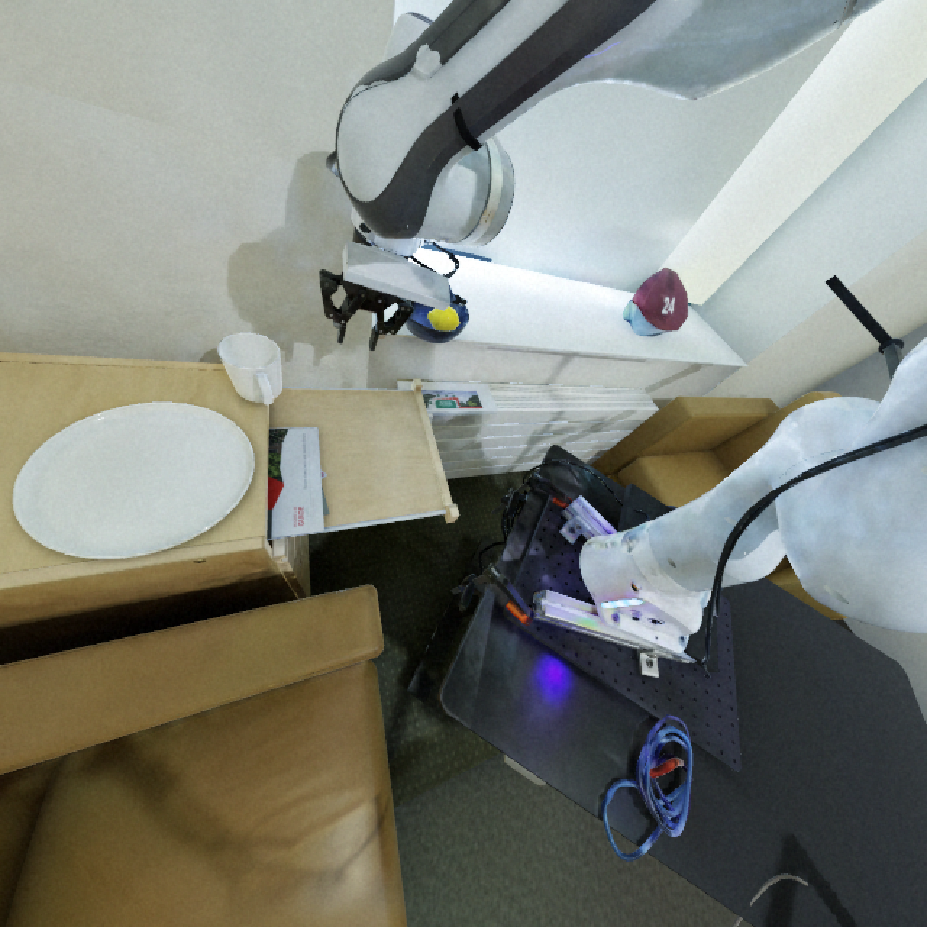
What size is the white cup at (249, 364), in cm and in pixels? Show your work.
Real span: about 12.2 cm
Edge pixels: (249, 333), (249, 401)
Span in the image = 401 - 333 = 68 px
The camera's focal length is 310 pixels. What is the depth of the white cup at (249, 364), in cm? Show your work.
Depth = focal length * real span / span in the image = 310 * 12.2 / 68 = 55.6 cm
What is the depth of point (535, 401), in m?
1.066
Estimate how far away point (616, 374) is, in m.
1.207
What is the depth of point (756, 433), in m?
1.396
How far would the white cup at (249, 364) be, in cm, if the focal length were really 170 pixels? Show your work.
Depth = focal length * real span / span in the image = 170 * 12.2 / 68 = 30.5 cm
